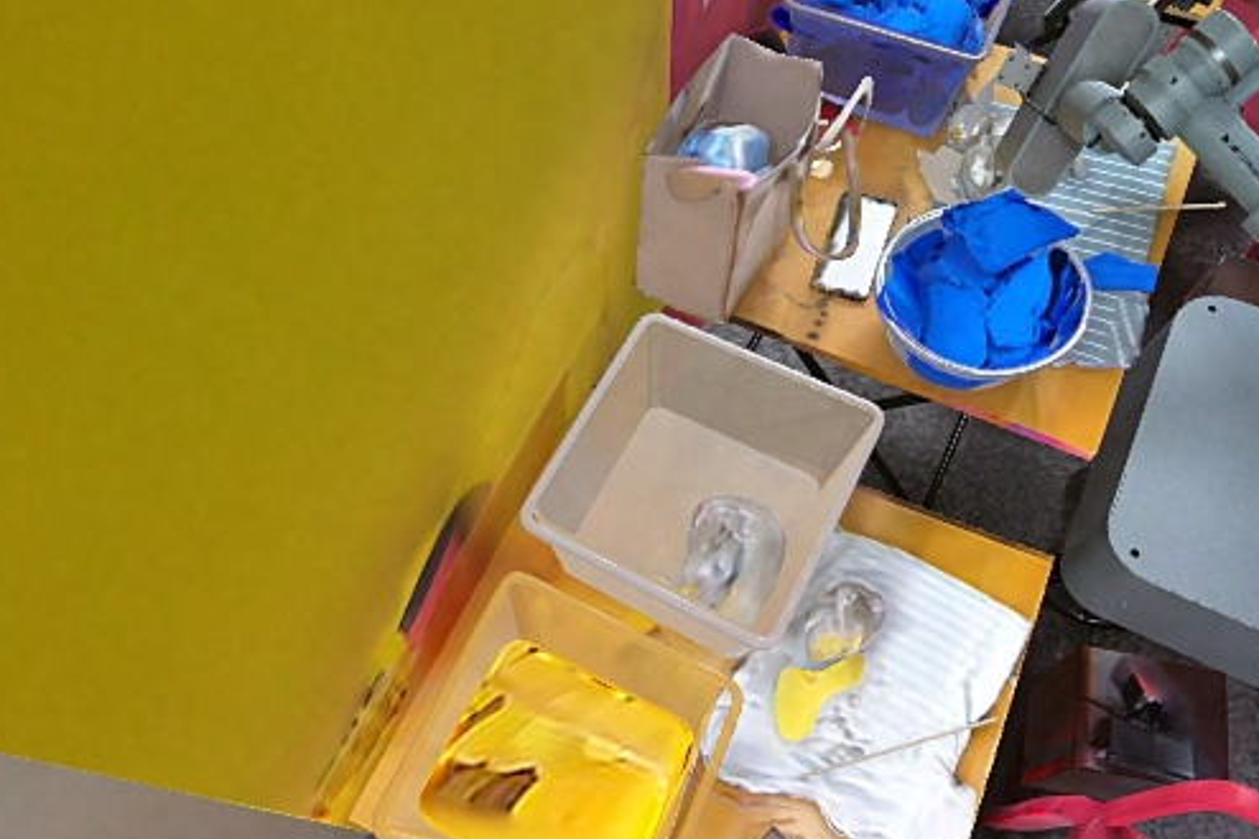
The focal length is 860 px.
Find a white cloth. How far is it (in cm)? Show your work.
Position in the image: (913, 789)
Edge pixels: (825, 815), (942, 572)
Span in the image = √((942 - 825)² + (815 - 572)²) = 270 px
Real span ≈ 31.2 cm
Distance from the camera = focal length · real span / span in the image = 860 · 31.2 / 270 = 99.4 cm
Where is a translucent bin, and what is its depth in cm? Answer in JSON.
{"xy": [694, 450], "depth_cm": 106.7}
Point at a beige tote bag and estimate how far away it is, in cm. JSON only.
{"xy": [699, 269], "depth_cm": 101.2}
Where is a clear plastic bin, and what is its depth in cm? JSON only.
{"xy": [923, 98], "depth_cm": 111.9}
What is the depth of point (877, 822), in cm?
89.4
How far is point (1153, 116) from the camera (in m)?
0.606
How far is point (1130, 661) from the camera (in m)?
1.259
